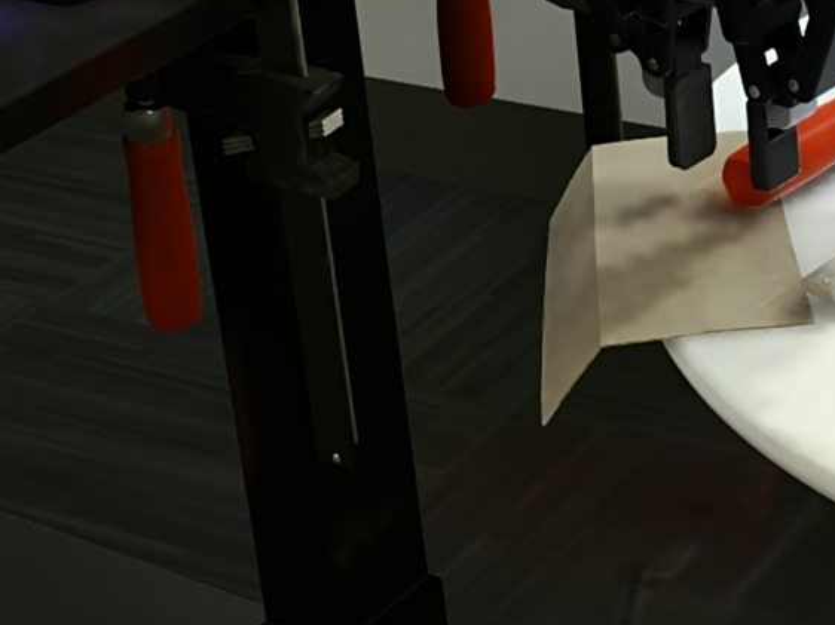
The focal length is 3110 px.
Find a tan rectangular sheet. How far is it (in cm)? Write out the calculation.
Location: (696, 257)
Endpoints: (545, 294), (782, 204)
Apparent span = √((782 - 545)² + (294 - 204)²) = 254 px
Real span ≈ 9.7 cm
Distance from the camera = focal length · real span / apparent span = 3110 · 9.7 / 254 = 118.8 cm
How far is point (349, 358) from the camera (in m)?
1.441
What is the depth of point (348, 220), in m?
1.419
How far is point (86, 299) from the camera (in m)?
2.814
